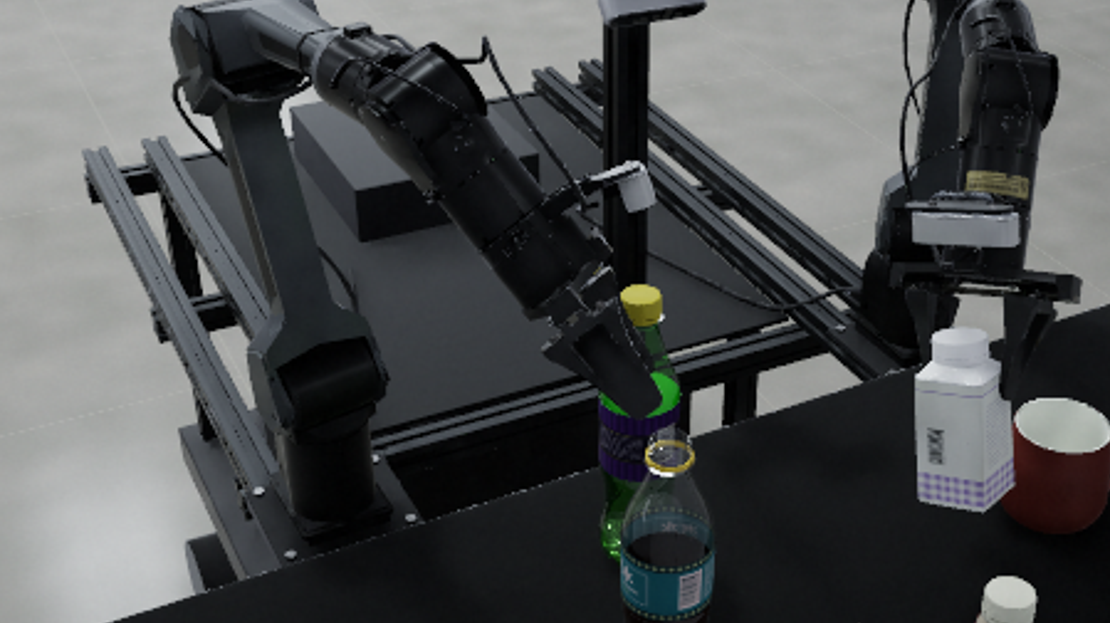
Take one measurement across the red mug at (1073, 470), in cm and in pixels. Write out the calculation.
Physical size ≈ 11.1 cm
Edge pixels: (1063, 533), (1085, 404)
Size in pixels = √((1085 - 1063)² + (533 - 404)²) = 131 px
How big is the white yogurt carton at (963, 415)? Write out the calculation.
Physical size ≈ 13.4 cm
Edge pixels: (960, 326), (967, 509)
Size in pixels = √((967 - 960)² + (509 - 326)²) = 183 px
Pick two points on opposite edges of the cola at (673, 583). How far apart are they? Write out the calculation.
Physical size ≈ 6.0 cm
Edge pixels: (620, 583), (711, 583)
Size in pixels = 711 - 620 = 91 px
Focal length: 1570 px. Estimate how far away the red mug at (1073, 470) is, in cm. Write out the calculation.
Distance = focal length × physical size / size in pixels = 1570 × 11.1 / 131 = 133.0 cm
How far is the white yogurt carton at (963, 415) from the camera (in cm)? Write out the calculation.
Distance = focal length × physical size / size in pixels = 1570 × 13.4 / 183 = 115.0 cm
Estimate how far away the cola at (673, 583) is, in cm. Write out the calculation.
Distance = focal length × physical size / size in pixels = 1570 × 6.0 / 91 = 103.5 cm
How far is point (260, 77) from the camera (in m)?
1.193
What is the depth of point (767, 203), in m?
1.895
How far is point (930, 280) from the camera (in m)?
1.185
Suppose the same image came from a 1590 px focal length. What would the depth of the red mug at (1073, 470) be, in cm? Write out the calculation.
Distance = focal length × physical size / size in pixels = 1590 × 11.1 / 131 = 134.7 cm
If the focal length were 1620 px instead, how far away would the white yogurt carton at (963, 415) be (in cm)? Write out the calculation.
Distance = focal length × physical size / size in pixels = 1620 × 13.4 / 183 = 118.6 cm
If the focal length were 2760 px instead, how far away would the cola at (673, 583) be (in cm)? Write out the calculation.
Distance = focal length × physical size / size in pixels = 2760 × 6.0 / 91 = 182.0 cm
